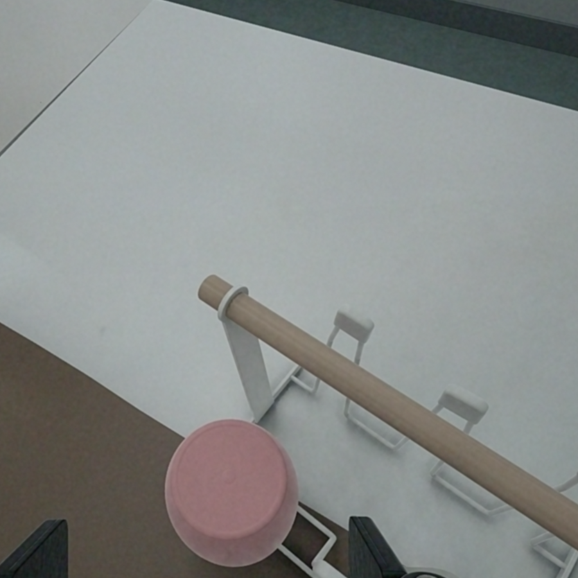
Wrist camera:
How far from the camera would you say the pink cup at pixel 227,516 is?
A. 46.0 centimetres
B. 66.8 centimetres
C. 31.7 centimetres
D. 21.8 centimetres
D.
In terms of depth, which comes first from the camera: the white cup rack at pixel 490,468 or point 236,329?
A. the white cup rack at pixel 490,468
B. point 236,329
A.
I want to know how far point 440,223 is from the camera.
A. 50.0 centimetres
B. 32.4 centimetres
A.
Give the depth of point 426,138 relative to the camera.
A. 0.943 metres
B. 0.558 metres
B.
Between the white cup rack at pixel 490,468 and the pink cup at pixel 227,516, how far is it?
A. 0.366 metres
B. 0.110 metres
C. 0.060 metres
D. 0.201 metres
B.
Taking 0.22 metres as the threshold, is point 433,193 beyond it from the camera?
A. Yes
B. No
A.
